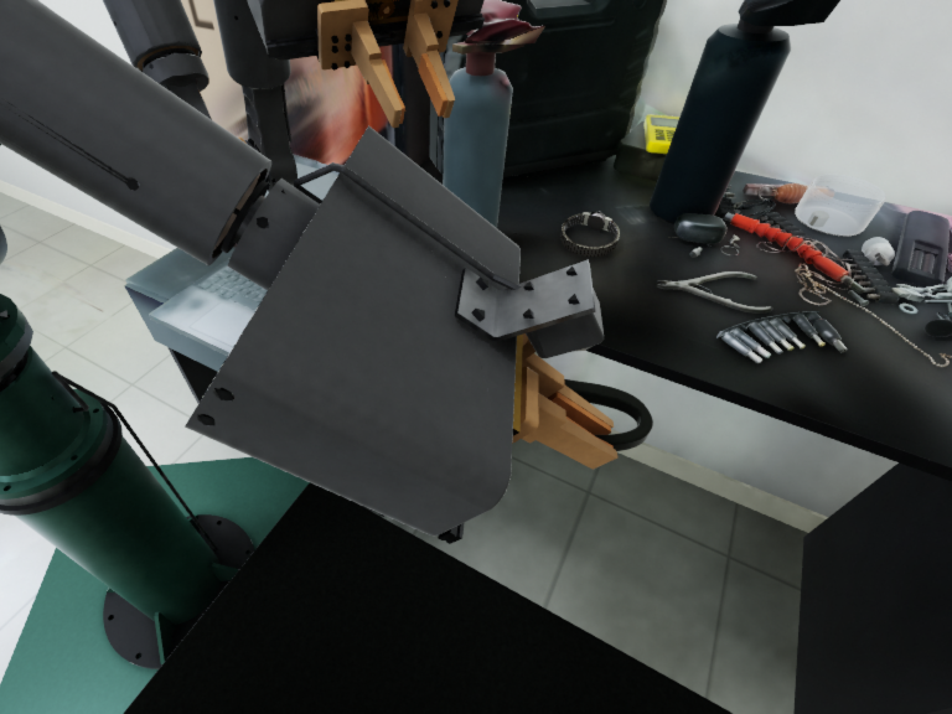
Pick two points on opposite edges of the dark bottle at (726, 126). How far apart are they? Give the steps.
Physical size ≈ 8.3 cm
Edge pixels: (683, 107), (750, 137)
Apparent size = √((750 − 683)² + (137 − 107)²) = 73 px
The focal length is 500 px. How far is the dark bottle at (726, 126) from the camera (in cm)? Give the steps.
Distance = focal length × physical size / apparent size = 500 × 8.3 / 73 = 56.8 cm
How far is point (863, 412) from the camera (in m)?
0.45
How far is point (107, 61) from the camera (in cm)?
14.5
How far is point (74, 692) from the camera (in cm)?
76.0
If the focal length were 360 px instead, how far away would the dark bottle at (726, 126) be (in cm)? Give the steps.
Distance = focal length × physical size / apparent size = 360 × 8.3 / 73 = 40.9 cm
